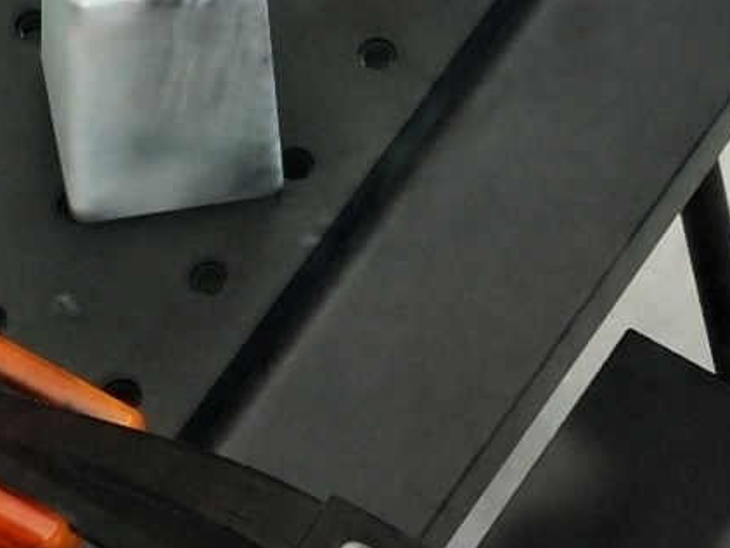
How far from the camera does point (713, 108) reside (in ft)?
2.06

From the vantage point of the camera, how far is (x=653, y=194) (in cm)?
61.9

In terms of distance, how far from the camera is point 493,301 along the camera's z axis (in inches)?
23.94

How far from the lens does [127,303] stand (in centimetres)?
59.2

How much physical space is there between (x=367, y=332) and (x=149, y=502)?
0.07m

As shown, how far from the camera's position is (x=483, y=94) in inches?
24.75

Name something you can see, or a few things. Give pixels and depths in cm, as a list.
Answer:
- white block (116, 50): 56.2 cm

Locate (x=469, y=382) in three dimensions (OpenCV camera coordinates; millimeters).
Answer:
(17, 17, 600)

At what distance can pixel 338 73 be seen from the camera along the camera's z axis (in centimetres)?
61.6

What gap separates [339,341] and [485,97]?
2.09 inches

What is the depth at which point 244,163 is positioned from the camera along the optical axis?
0.59m

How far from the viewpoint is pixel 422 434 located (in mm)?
595

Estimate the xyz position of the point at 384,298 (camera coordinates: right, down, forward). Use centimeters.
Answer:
(0.3, 0.4, 60.8)
